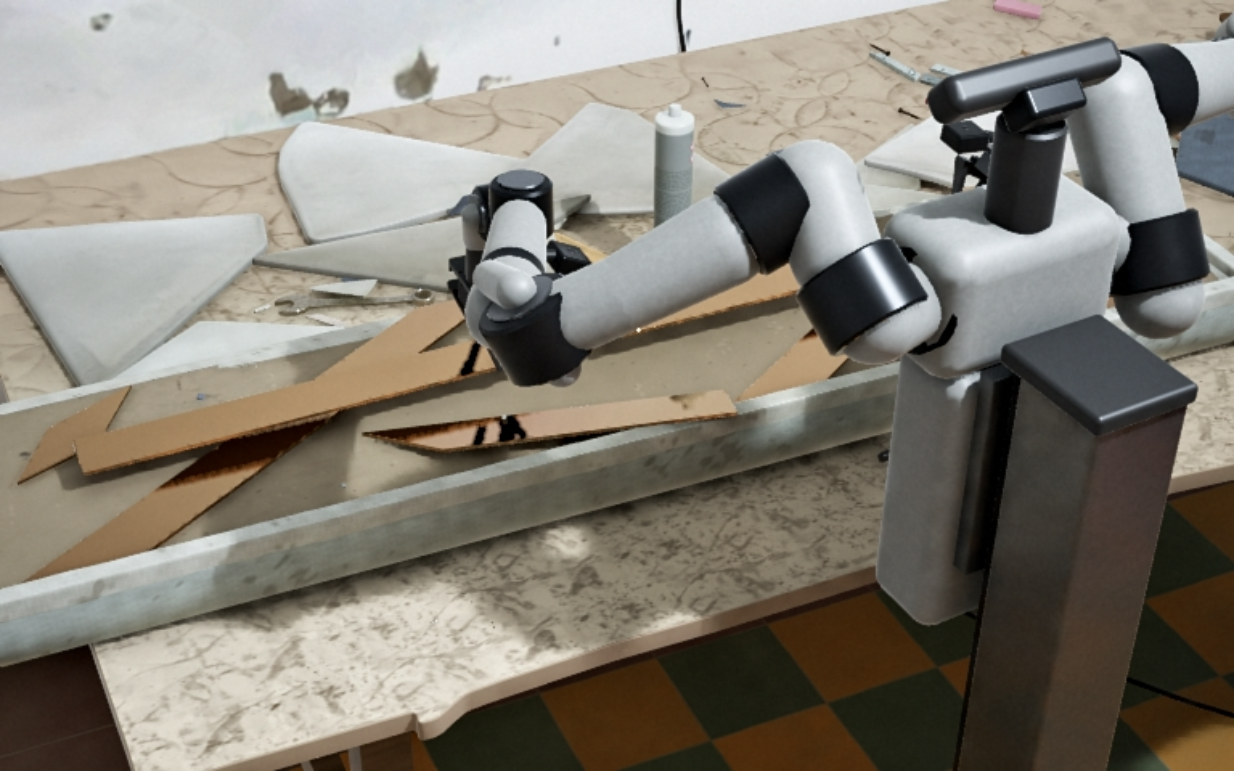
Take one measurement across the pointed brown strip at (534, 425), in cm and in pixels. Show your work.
Real size: about 35.5 cm
Edge pixels: (397, 443), (731, 401)
Size in the image = sqrt((731 - 397)^2 + (443 - 401)^2) = 337 px
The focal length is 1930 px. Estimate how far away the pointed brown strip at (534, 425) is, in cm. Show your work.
Distance = focal length * real size / size in the image = 1930 * 35.5 / 337 = 203.3 cm
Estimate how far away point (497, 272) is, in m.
1.66
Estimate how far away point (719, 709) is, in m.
3.00
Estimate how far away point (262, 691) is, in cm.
182.0
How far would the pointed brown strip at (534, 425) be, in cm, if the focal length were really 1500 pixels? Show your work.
Distance = focal length * real size / size in the image = 1500 * 35.5 / 337 = 158.0 cm
